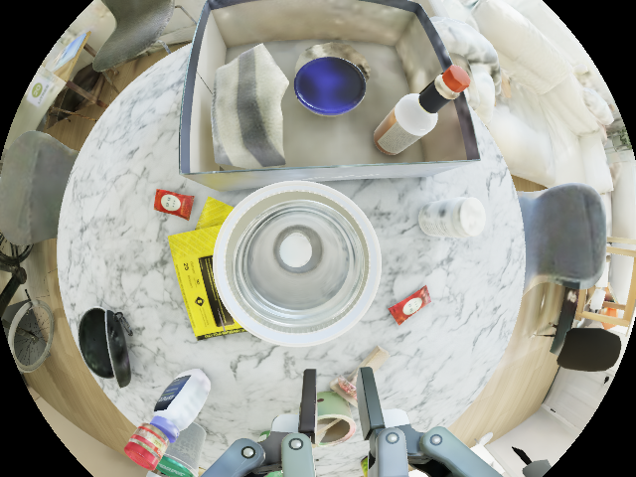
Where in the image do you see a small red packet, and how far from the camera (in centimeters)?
(406, 307), 30.9 centimeters

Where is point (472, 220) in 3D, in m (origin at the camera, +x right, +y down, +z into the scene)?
(0.179, -0.021, 0.219)

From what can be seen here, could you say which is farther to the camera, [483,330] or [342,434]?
[483,330]

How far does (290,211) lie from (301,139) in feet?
0.521

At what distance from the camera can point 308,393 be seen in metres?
0.088

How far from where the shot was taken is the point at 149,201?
0.901 feet

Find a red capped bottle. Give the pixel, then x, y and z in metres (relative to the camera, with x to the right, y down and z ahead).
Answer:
(405,114), at (0.092, -0.129, 0.198)

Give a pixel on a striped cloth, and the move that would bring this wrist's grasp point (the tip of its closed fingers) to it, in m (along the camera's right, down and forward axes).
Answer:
(259, 87), offset (-0.069, -0.227, 0.078)

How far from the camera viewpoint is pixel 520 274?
34.1cm

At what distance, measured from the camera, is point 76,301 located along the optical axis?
0.263 m

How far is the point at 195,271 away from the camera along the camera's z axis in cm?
26.8

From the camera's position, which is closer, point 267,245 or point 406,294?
point 267,245

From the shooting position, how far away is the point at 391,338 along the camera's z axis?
1.043ft

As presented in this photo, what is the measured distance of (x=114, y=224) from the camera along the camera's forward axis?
0.883 feet

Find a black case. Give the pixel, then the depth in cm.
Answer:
(107, 362), 26.7 cm

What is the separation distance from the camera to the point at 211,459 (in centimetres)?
30.5

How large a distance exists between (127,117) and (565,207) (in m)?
1.440

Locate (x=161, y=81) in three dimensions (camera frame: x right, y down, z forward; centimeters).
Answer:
(-27.6, -27.6, 26.2)

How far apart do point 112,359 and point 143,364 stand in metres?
0.074

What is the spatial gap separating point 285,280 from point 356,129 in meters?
0.227

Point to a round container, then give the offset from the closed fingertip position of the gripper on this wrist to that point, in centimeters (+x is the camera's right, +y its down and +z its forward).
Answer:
(325, 285), offset (-0.3, -3.0, 11.0)

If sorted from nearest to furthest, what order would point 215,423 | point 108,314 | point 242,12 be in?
point 242,12
point 108,314
point 215,423
